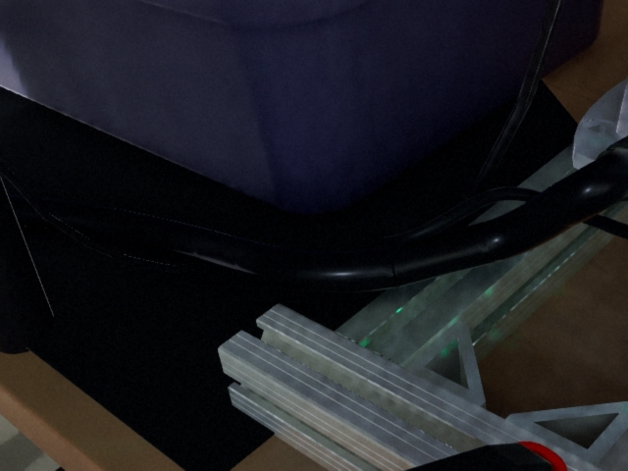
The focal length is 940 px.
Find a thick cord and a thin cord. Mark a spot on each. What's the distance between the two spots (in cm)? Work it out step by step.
Thick cord: at (500, 231), depth: about 40.5 cm
Thin cord: at (482, 200), depth: about 41.5 cm
Offset in the image plane: about 1.5 cm
Depth offset = 41.5 - 40.5 = 1.0 cm
Total distance = sqrt(offset in the image plane^2 + depth offset^2) = sqrt(1.5^2 + 1.0^2) = 1.8 cm
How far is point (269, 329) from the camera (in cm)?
41.5
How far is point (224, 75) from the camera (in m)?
0.511
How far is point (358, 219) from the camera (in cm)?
53.9
